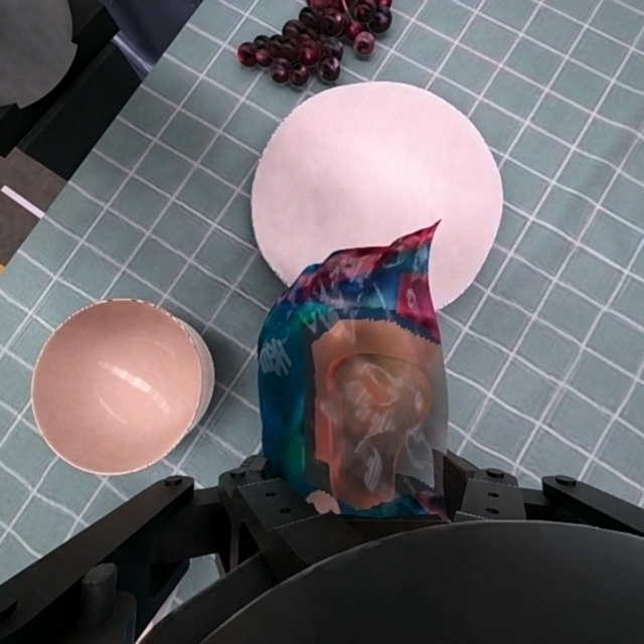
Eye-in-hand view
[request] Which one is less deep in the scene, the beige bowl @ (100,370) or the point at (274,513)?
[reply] Looks like the point at (274,513).
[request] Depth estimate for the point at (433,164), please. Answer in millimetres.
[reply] Around 258 millimetres.
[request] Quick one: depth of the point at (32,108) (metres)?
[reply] 0.276 metres from the camera.
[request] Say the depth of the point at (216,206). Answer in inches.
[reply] 10.6 inches or so.
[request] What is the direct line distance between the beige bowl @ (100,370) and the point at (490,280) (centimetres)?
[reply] About 33.4 centimetres, straight-line.
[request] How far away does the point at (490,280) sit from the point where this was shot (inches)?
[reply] Roughly 10.0 inches.
